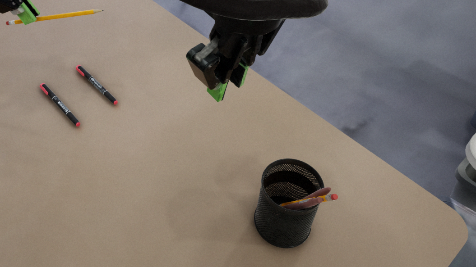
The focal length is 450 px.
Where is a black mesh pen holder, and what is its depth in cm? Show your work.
Position in the image: (274, 226)
Edge pixels: (275, 246), (299, 160)
Apparent span = sqrt((299 - 275)^2 + (246 - 160)^2) = 89 px
Real span ≈ 12.7 cm
Depth = focal length * real span / apparent span = 450 * 12.7 / 89 = 64.2 cm
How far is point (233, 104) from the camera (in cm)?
83.7
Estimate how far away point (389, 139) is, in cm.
190.7
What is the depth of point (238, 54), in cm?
47.6
